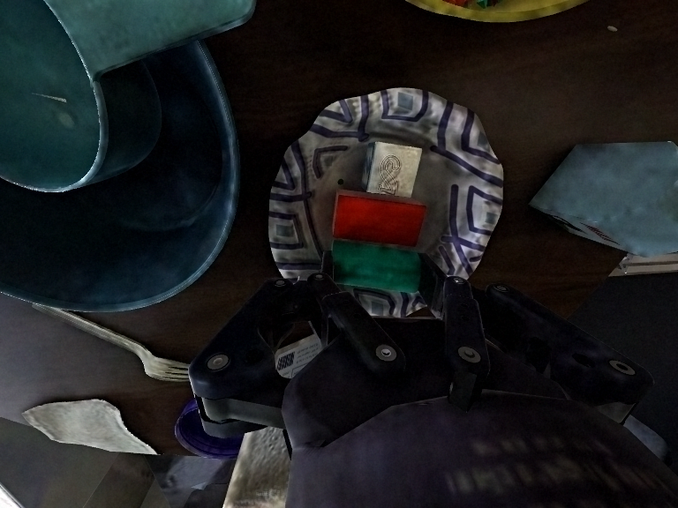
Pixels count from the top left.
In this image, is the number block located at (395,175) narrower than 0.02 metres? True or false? False.
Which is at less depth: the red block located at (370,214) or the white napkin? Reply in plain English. The red block, I think.
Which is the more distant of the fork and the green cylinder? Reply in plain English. Farther: the fork
